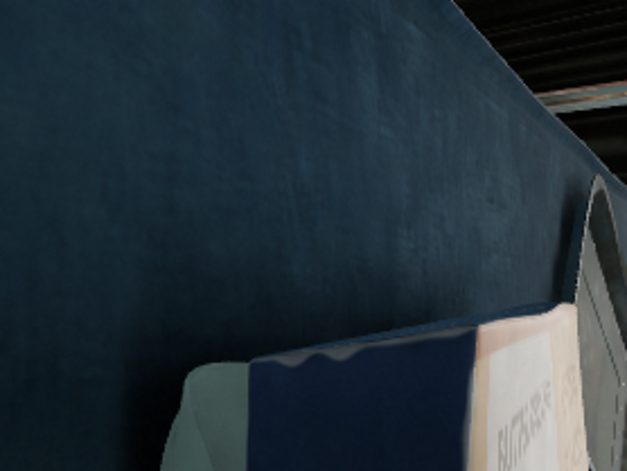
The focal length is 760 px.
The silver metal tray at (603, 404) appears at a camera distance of 53.3 centimetres.
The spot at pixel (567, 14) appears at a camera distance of 65.1 centimetres.
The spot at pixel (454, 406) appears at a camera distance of 10.3 centimetres.
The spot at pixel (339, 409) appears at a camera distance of 11.7 centimetres.
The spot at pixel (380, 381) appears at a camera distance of 11.2 centimetres.
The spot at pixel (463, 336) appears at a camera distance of 10.4 centimetres.
